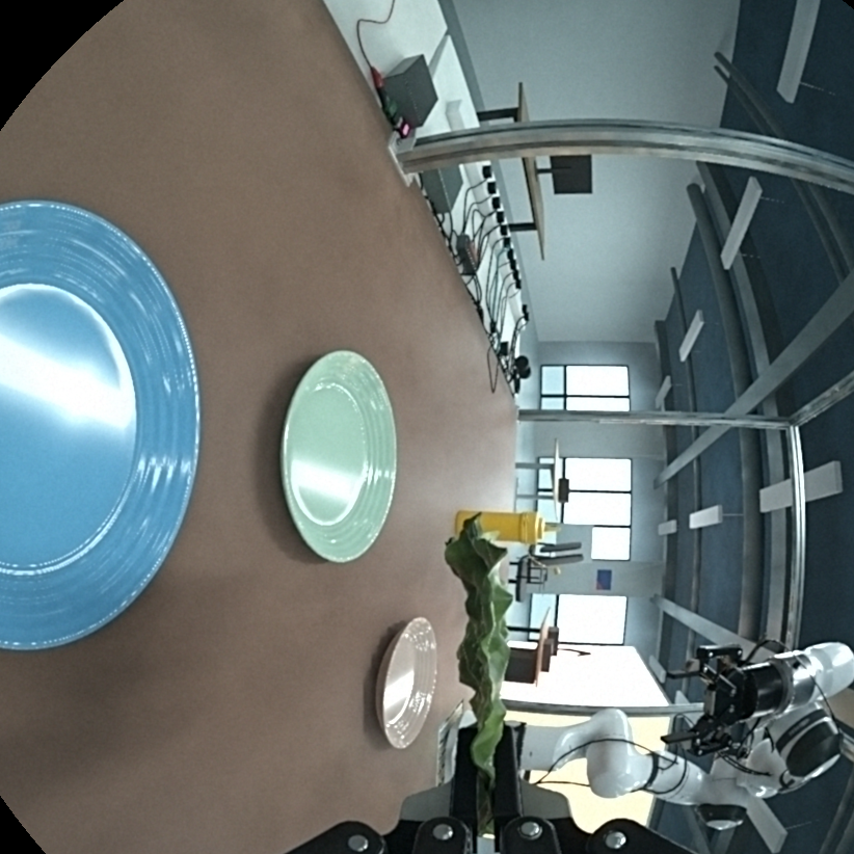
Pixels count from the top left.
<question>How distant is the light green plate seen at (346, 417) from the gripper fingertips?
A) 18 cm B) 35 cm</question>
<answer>B) 35 cm</answer>
